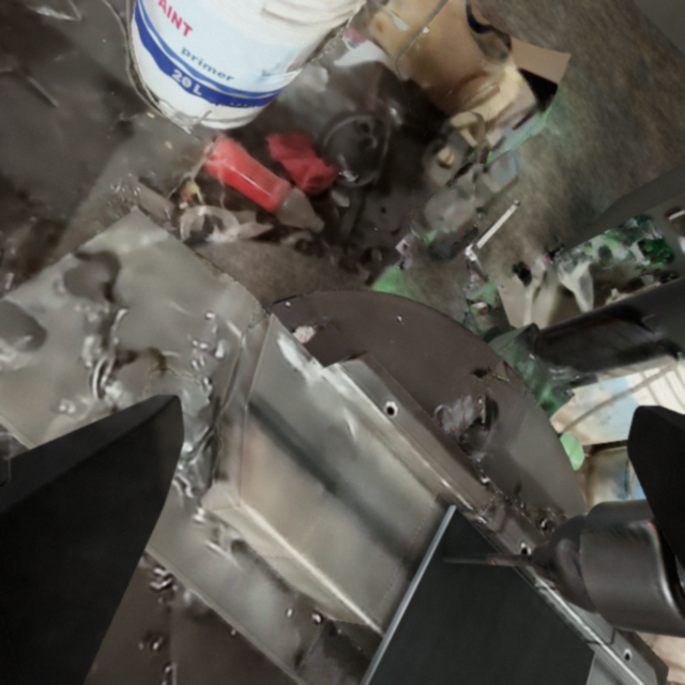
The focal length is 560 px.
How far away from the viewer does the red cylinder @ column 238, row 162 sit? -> 996 millimeters.
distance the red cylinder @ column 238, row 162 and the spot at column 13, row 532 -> 1005 millimeters.
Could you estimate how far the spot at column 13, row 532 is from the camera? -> 63 millimeters.
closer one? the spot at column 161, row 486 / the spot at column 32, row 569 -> The spot at column 32, row 569.
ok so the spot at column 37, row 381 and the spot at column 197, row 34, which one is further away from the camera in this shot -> The spot at column 197, row 34.
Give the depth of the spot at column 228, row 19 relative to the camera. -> 827 millimeters.
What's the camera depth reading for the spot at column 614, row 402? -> 1208 millimeters.
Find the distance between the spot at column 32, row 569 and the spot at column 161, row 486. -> 32 millimeters.
